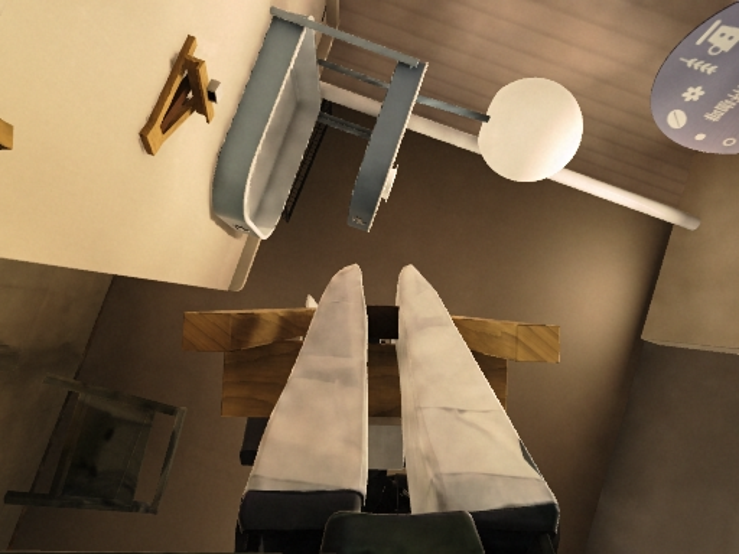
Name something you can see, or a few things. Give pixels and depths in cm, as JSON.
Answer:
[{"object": "easel", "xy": [159, 117], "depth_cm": 48.7}, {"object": "tray", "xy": [272, 163], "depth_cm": 102.7}]

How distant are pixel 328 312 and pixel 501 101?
2.854 ft

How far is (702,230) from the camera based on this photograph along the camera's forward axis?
1.03m

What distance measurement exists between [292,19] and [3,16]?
1.647 feet

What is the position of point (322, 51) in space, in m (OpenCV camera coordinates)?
(-0.111, -0.536, 1.097)

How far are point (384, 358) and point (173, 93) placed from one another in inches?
18.86

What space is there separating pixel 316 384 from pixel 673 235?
1287mm

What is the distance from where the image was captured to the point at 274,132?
3.154 ft

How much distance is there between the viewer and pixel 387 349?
0.13 m

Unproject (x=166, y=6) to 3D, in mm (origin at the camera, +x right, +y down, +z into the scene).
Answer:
(-197, -263, 449)

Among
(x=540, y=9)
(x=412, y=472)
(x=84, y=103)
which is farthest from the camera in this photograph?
(x=540, y=9)

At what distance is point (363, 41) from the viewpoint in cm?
71.7

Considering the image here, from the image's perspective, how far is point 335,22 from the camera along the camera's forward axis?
1.09 m

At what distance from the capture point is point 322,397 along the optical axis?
0.266ft

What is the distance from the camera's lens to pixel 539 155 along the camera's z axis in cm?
85.1

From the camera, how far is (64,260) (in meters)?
0.43

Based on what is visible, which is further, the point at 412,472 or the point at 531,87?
the point at 531,87
